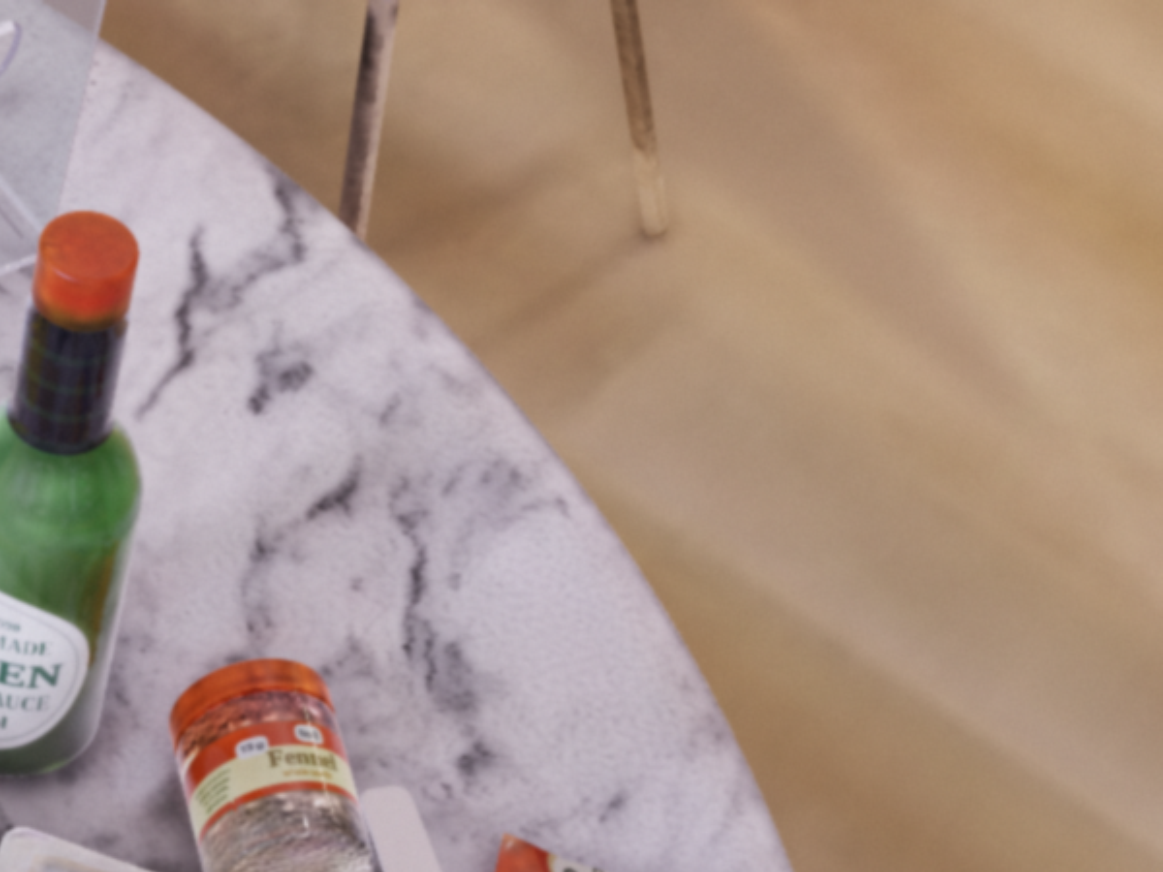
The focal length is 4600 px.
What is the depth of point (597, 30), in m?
2.53
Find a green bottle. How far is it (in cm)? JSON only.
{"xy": [6, 688], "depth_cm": 117.9}
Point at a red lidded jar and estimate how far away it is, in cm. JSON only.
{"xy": [299, 822], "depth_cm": 115.8}
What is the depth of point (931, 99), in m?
2.53
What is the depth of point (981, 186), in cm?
249.4
